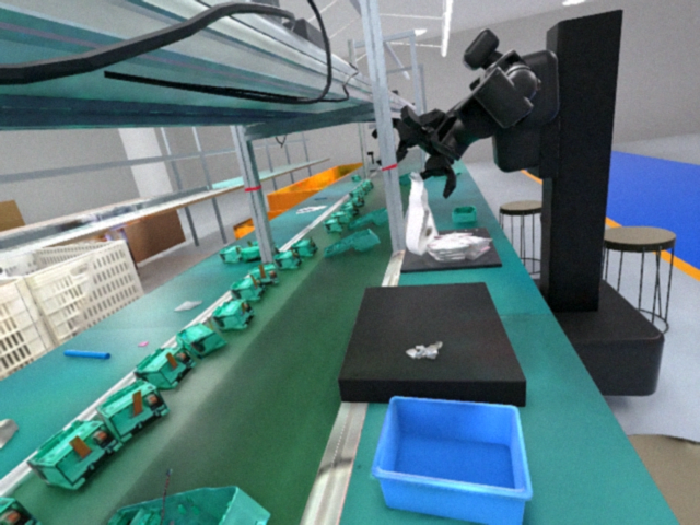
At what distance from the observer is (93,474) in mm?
496

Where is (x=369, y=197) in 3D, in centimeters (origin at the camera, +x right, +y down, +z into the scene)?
(11.4, -38.7, 222.1)

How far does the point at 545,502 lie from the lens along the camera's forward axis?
1.174ft

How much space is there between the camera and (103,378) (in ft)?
2.319

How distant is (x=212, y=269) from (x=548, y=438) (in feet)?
3.687

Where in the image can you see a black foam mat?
[427, 263]

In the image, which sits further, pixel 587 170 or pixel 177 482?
pixel 587 170

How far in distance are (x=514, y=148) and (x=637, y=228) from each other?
1023mm

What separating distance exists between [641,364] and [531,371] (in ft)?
3.443

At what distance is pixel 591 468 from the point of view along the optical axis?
1.260 ft

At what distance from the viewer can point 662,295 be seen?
82.51 inches

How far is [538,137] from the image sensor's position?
127.0cm

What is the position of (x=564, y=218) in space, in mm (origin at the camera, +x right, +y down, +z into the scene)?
(780, -161, 1356)

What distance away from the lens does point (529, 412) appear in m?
0.466

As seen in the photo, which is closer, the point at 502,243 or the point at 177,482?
the point at 177,482

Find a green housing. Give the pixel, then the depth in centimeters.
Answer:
[380, 216], 150.0 centimeters

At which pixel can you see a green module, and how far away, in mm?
(247,291), 953 mm

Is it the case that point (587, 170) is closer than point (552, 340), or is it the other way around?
point (552, 340)

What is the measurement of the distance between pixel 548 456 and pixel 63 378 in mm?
841

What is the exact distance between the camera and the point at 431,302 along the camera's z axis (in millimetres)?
697

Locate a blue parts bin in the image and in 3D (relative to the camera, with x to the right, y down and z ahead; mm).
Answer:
[440,454], at (102, 217, 423)
